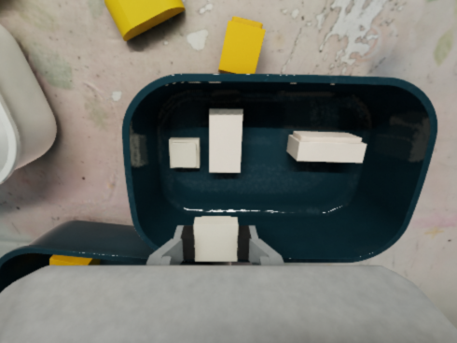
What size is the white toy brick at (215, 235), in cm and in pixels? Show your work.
Actual size ≈ 3.4 cm
Edge pixels: (215, 215), (215, 261)
Size in pixels = 261 − 215 = 46 px
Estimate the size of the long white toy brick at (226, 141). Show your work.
Actual size ≈ 6.5 cm
Edge pixels: (226, 107), (226, 172)
Size in pixels = 172 − 107 = 65 px
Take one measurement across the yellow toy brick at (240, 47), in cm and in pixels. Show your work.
Actual size ≈ 3.1 cm
Edge pixels: (223, 43), (260, 52)
Size in pixels = √((260 − 223)² + (52 − 43)²) = 38 px
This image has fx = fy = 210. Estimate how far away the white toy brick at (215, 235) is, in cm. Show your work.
Distance = focal length × actual size ÷ size in pixels = 210 × 3.4 ÷ 46 = 15.5 cm
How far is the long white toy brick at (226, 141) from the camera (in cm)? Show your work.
Distance = focal length × actual size ÷ size in pixels = 210 × 6.5 ÷ 65 = 21.0 cm
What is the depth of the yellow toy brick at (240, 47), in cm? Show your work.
Distance = focal length × actual size ÷ size in pixels = 210 × 3.1 ÷ 38 = 17.1 cm
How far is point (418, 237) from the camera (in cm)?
26.5
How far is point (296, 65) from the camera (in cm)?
20.8
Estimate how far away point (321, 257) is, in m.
0.193
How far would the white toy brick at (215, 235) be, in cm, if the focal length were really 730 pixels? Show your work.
Distance = focal length × actual size ÷ size in pixels = 730 × 3.4 ÷ 46 = 54.0 cm
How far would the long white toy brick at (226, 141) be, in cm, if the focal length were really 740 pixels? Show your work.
Distance = focal length × actual size ÷ size in pixels = 740 × 6.5 ÷ 65 = 74.0 cm
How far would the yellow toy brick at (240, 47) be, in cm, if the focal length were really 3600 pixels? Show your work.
Distance = focal length × actual size ÷ size in pixels = 3600 × 3.1 ÷ 38 = 293.7 cm
